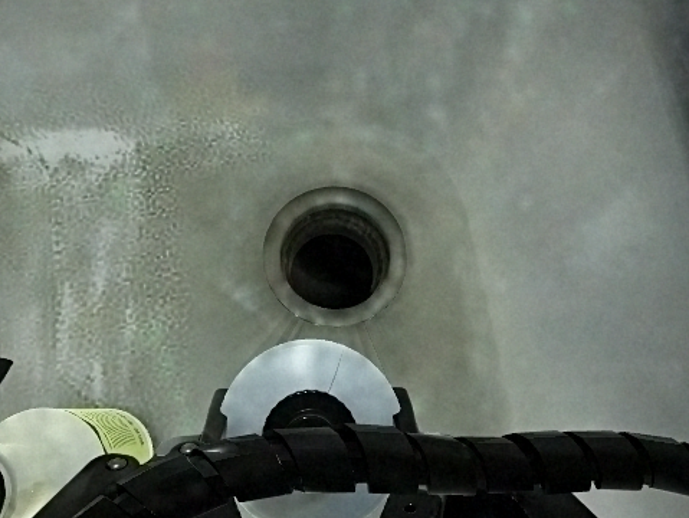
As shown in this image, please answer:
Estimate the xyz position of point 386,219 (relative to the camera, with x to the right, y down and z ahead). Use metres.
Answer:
(0.032, -0.031, 0.460)

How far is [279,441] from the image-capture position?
10.8 centimetres

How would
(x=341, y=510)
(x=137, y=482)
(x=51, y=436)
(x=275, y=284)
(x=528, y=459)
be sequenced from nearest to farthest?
(x=137, y=482) < (x=528, y=459) < (x=341, y=510) < (x=51, y=436) < (x=275, y=284)

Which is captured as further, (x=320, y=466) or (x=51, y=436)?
(x=51, y=436)

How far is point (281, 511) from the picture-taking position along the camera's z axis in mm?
174

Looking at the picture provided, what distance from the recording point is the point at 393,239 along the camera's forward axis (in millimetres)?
457

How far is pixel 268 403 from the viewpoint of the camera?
0.580ft

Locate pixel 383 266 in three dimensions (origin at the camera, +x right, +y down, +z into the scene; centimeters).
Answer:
(3.1, 0.7, 48.0)

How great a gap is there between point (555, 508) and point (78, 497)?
0.11 meters

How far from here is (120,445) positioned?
331 millimetres

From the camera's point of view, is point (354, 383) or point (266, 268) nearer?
point (354, 383)

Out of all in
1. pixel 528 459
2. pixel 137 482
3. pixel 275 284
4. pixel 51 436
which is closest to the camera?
pixel 137 482

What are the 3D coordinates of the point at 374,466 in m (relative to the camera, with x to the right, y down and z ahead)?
(0.005, 0.038, 0.108)

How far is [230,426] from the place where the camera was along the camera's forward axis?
0.18m

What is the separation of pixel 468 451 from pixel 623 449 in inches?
1.34

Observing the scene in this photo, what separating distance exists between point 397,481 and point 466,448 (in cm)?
1.7

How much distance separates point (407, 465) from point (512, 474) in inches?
0.93

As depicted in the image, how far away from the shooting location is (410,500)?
135 mm

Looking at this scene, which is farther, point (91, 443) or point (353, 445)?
point (91, 443)

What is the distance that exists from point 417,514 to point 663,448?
2.12 inches

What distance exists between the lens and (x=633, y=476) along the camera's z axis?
0.12 metres

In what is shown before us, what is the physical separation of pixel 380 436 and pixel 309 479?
1.6cm

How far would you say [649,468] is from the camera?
0.414 feet
